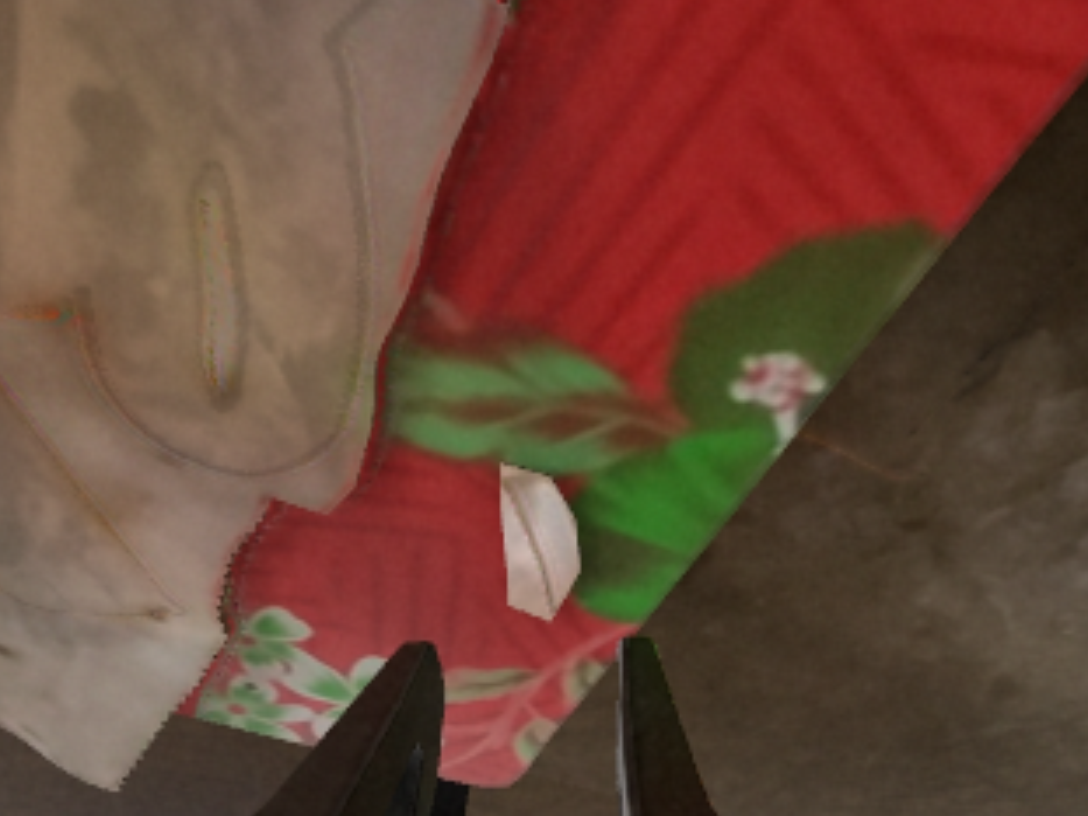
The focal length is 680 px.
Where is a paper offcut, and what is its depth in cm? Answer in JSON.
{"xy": [537, 509], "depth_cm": 12.6}
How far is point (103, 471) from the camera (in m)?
0.118
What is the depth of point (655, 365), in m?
0.110
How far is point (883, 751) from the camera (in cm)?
81.1
